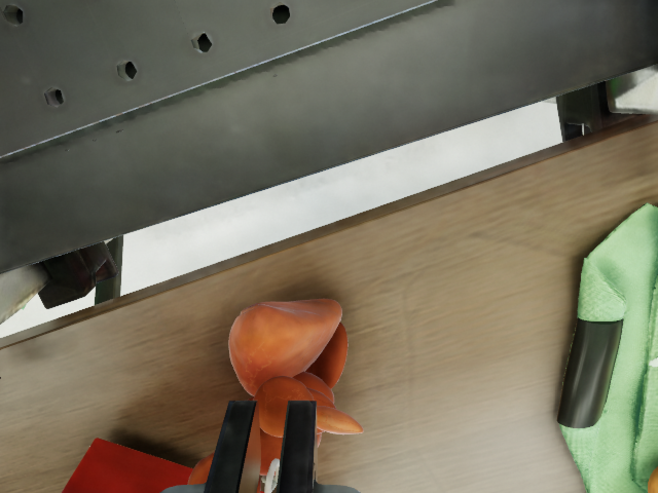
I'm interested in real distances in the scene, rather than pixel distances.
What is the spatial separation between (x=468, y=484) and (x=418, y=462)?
26mm

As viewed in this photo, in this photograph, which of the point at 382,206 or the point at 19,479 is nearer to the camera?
the point at 382,206

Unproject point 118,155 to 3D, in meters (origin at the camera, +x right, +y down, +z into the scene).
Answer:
(-0.073, -0.032, 0.184)

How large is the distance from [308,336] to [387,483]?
10.8 cm

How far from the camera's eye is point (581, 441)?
22.4cm

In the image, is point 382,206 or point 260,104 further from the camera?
point 382,206

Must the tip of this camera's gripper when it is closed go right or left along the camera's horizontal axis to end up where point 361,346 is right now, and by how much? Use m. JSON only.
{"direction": "right", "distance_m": 0.028}

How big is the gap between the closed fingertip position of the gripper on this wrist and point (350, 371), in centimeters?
8.3

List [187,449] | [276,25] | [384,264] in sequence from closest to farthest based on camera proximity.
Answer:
1. [276,25]
2. [384,264]
3. [187,449]

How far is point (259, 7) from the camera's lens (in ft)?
0.516

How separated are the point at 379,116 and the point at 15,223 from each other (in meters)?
0.137

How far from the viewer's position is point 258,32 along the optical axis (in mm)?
159

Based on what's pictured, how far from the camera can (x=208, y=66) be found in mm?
163

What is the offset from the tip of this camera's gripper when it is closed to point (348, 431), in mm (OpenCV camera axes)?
(21, 10, 27)

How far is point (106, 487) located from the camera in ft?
0.660

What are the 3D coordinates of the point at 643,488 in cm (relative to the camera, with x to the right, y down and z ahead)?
(13.8, 10.7, 23.2)

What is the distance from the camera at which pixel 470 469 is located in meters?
0.238

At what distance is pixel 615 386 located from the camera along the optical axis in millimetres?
219

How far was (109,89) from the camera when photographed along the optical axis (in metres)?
0.165

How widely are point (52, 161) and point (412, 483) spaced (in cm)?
20.1

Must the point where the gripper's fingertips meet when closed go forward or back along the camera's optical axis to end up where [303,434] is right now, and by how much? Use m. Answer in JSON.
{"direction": "back", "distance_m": 0.018}

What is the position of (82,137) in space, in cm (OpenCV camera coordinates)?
(-8.5, -3.8, 18.2)

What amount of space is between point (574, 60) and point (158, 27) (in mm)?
132

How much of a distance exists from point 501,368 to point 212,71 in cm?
16.1

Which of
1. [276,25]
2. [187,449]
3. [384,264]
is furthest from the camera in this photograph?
[187,449]

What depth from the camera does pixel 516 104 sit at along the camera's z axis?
17.7 cm

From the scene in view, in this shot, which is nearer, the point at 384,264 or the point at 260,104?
the point at 260,104
